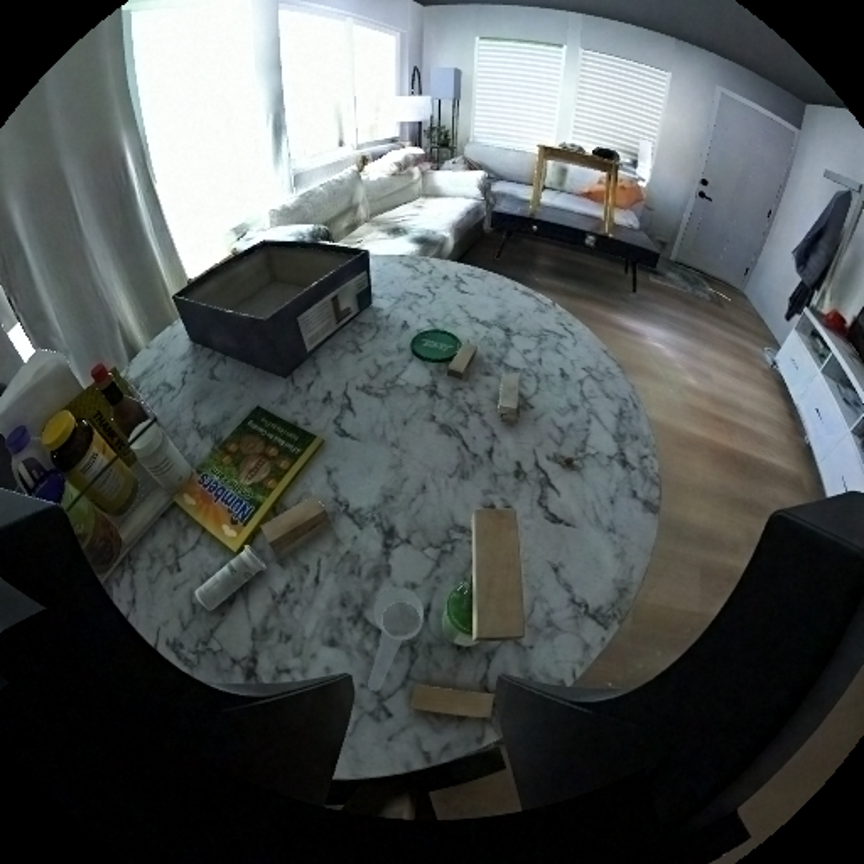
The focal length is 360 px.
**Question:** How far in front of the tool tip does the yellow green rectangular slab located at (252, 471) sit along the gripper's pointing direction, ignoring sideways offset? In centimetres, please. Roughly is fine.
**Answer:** 33

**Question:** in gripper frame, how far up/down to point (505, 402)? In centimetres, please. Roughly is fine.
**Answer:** up by 6

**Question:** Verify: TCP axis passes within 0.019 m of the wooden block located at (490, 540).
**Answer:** No

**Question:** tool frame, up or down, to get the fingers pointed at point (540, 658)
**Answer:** down

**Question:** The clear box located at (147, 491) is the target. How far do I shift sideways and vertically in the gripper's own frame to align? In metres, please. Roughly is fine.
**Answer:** left by 0.36; down by 0.04

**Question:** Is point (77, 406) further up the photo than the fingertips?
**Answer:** Yes

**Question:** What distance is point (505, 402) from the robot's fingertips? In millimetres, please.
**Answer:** 421

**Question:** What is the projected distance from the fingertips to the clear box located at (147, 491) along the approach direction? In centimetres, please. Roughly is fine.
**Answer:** 25

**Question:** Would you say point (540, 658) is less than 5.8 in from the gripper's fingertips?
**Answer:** No

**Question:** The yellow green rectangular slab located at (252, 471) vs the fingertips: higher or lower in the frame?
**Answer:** Higher

